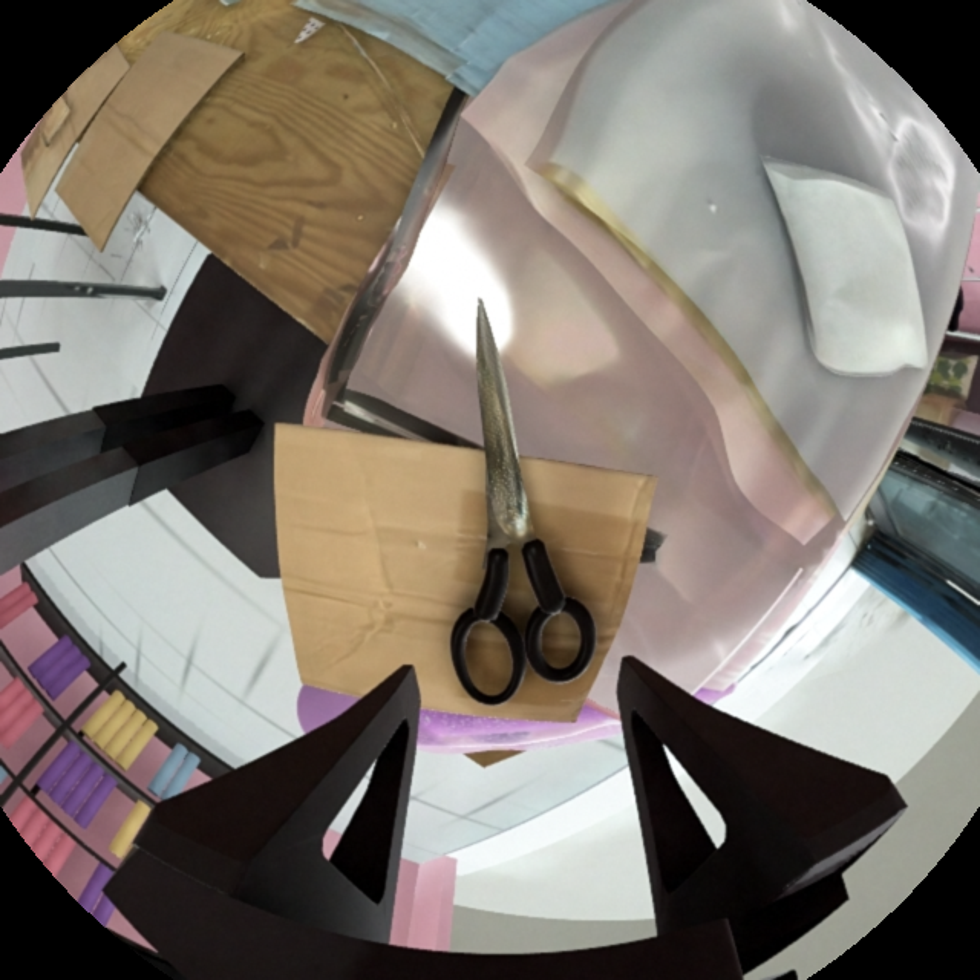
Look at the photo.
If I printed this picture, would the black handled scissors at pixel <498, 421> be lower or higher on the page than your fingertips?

Higher

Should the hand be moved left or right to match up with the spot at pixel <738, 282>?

Right

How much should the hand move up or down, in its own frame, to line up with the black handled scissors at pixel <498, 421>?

Up 2.3 inches

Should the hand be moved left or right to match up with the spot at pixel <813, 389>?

Right

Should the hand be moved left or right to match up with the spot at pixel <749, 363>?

Right

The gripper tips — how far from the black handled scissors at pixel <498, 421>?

3.8 inches

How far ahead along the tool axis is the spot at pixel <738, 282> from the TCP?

3.0 inches

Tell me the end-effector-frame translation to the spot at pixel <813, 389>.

Right 5.7 inches, up 3.2 inches, forward 3.0 inches

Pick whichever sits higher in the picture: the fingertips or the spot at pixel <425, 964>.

The fingertips

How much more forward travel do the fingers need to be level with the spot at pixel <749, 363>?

3.1 inches

